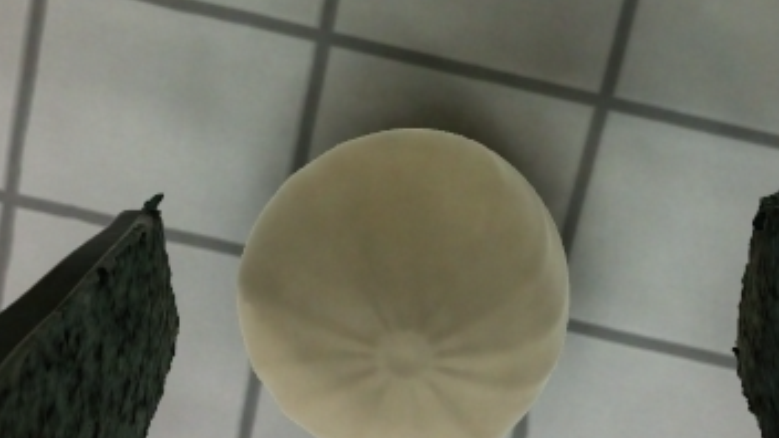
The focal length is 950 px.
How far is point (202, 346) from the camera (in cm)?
16.7
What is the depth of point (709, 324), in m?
0.17
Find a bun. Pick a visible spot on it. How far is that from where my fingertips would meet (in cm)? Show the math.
Where the fingertips would meet: pixel (455, 264), depth ≈ 12.6 cm
Bun: pixel (417, 259), depth ≈ 12.5 cm
Forward = object depth - fingertip depth = 12.5 - 12.6 = -0.1 cm
Right of the fingertips ≈ -0.5 cm
Down from the fingertips ≈ -0.1 cm
Total distance = √(forward² + right² + down²) = √((-0.1)² + (-0.5)² + (-0.1)²) = 0.5 cm
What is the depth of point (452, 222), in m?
0.13
